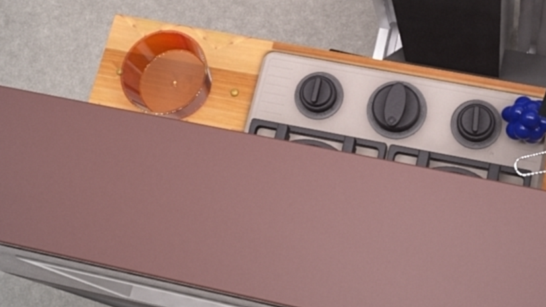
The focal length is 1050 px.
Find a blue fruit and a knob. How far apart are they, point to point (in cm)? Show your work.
Blue fruit: pixel (530, 132), depth ≈ 104.0 cm
Knob: pixel (387, 107), depth ≈ 106.8 cm
Offset across the image ≈ 14.3 cm
Depth offset = 106.8 - 104.0 = 2.8 cm
Total distance = √(offset across the image² + depth offset²) = √(14.3² + 2.8²) = 14.6 cm
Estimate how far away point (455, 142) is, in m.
1.070
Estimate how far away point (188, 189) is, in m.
0.608
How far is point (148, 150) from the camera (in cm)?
61.9
